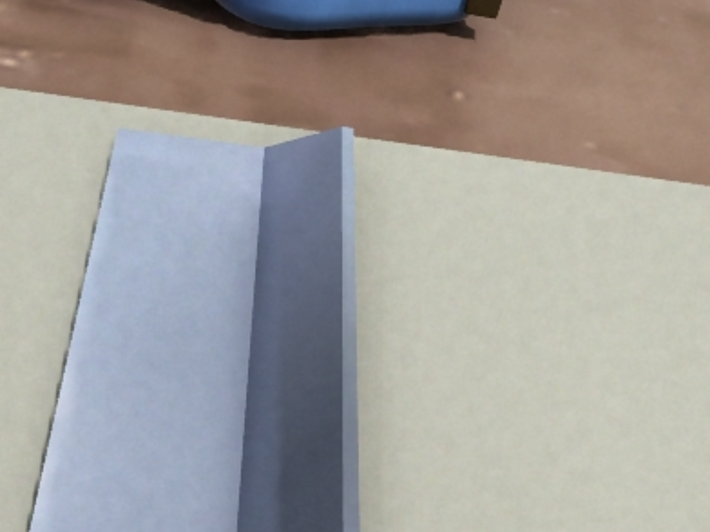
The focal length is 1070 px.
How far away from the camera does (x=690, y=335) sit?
0.15 m

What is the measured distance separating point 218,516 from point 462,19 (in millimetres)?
168

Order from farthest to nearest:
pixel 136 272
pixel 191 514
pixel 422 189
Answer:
1. pixel 422 189
2. pixel 136 272
3. pixel 191 514

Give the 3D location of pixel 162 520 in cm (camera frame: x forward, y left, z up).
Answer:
(11.1, 1.9, -2.6)

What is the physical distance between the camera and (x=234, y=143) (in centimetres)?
15.2

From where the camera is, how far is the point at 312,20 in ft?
0.77

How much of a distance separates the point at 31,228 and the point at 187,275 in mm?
21

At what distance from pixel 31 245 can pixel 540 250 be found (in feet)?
0.22

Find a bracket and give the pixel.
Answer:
(258, 245)

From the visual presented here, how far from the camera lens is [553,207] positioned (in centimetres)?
15.9

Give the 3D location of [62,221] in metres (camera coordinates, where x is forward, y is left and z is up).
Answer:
(0.139, 0.037, 0.006)

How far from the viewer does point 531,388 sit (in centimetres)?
13.4

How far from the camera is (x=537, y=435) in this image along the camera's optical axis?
13.0cm

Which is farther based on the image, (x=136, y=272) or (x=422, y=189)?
(x=422, y=189)

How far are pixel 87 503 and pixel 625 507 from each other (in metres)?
0.06

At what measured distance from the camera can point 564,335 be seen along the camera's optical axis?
0.464 ft

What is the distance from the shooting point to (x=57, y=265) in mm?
134

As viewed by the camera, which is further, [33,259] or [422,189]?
[422,189]
